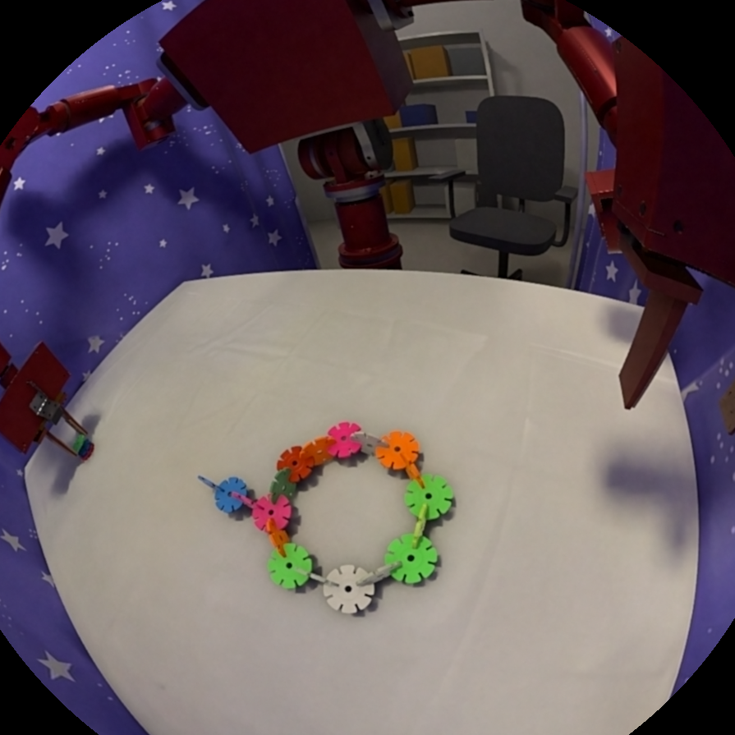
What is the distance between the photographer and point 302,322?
400mm

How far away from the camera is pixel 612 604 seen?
0.354 feet

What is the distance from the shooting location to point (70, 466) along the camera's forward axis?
0.980 feet

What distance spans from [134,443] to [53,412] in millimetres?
131

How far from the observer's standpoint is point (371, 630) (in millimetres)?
142

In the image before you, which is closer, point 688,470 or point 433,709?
point 433,709

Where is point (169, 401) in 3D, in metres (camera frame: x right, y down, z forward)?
(-0.268, 0.043, 0.345)

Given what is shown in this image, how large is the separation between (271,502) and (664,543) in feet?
1.030

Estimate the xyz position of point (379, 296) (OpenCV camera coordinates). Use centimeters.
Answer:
(1.7, -9.7, 40.7)

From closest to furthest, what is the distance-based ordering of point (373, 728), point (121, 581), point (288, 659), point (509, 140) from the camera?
point (373, 728) < point (288, 659) < point (121, 581) < point (509, 140)

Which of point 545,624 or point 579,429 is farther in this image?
point 579,429

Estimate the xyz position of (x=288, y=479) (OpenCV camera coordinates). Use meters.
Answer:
(-0.062, 0.086, 0.217)

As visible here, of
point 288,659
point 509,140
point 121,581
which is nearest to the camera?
point 288,659

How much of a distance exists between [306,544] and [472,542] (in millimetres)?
121

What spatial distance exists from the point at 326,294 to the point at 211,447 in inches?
10.75

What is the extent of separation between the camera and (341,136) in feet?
1.379

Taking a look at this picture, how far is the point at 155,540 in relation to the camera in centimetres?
20.5

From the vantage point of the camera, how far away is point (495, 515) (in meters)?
0.183

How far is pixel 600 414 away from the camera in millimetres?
215

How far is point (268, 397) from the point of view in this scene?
1.022 ft

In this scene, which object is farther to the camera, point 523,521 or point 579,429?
point 579,429

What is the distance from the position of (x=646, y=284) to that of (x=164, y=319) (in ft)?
2.385

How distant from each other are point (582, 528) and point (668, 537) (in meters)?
0.087
